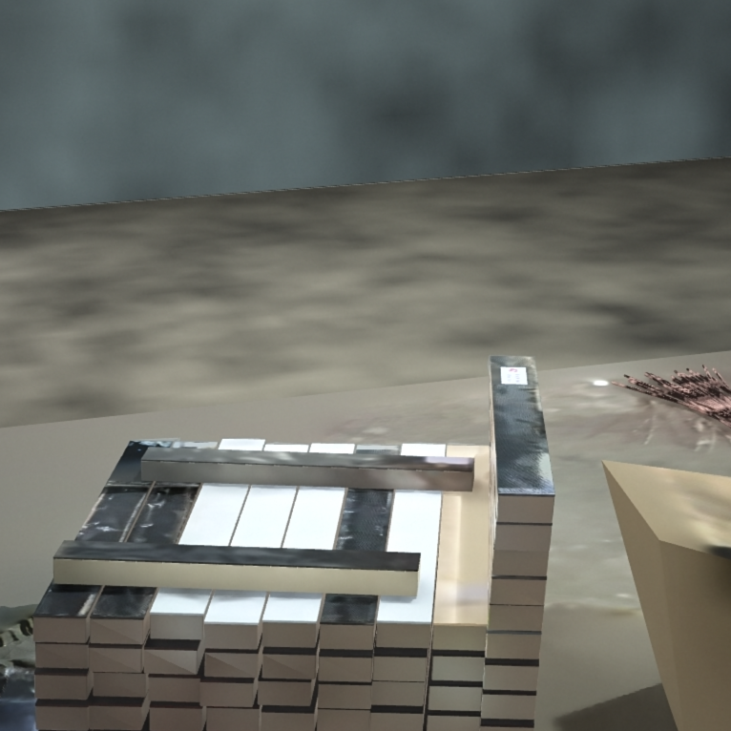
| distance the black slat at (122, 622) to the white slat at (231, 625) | 0.09 m |
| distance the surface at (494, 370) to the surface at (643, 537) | 0.22 m |
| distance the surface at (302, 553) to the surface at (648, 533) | 0.33 m |
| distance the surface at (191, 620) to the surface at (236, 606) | 0.04 m |
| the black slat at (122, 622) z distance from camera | 1.44 m |
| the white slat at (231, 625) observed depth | 1.43 m |
